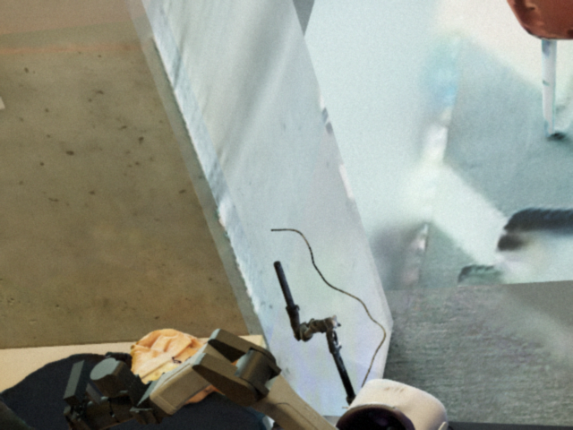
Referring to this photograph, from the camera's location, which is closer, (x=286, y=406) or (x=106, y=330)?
(x=286, y=406)

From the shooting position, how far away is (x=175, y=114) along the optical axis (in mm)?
4152

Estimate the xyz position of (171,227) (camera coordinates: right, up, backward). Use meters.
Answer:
(-0.226, -0.024, -4.339)

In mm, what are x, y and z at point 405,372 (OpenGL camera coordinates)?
(288, -381, -5366)

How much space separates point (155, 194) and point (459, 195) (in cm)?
168.0

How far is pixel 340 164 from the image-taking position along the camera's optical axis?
5.159 metres

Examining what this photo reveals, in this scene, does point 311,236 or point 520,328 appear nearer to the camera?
point 311,236

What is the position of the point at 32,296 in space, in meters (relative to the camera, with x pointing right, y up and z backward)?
(-0.521, -0.166, -4.544)

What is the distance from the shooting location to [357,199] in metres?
5.908

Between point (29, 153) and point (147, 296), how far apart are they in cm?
41.3

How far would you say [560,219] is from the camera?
18.493 ft

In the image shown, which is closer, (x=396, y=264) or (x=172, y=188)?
(x=172, y=188)

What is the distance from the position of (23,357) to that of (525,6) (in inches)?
66.26

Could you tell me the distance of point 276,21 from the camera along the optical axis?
4759mm

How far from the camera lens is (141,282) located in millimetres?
4459

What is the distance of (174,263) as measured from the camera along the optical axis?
440.6 centimetres

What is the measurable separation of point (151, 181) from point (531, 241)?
5.272 ft

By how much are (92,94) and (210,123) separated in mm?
275

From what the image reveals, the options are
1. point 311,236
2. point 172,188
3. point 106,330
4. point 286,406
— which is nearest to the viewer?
point 286,406

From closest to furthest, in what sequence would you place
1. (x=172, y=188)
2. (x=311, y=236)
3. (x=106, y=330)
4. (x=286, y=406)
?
(x=286, y=406) → (x=172, y=188) → (x=106, y=330) → (x=311, y=236)

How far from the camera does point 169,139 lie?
4183 mm

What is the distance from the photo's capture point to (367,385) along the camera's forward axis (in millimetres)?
4070

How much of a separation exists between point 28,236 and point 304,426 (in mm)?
840
